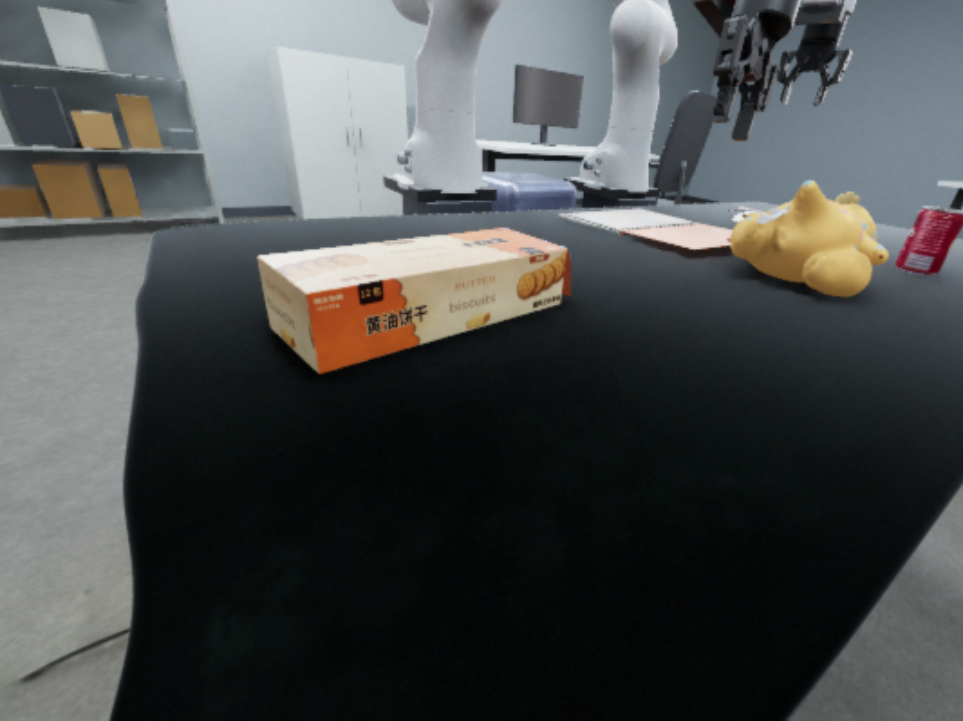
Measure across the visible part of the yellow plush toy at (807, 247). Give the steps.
Real size ≈ 9.7 cm
Endpoints: (796, 281), (825, 197)
Size in the image = √((825 − 796)² + (281 − 197)²) = 89 px
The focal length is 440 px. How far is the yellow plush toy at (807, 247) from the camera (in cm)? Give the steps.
Distance from the camera = focal length × real size / size in the image = 440 × 9.7 / 89 = 48.0 cm
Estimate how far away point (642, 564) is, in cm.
17.2
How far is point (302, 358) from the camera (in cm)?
28.9
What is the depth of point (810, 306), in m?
0.471
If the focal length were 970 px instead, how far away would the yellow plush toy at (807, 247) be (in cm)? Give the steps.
Distance from the camera = focal length × real size / size in the image = 970 × 9.7 / 89 = 105.7 cm
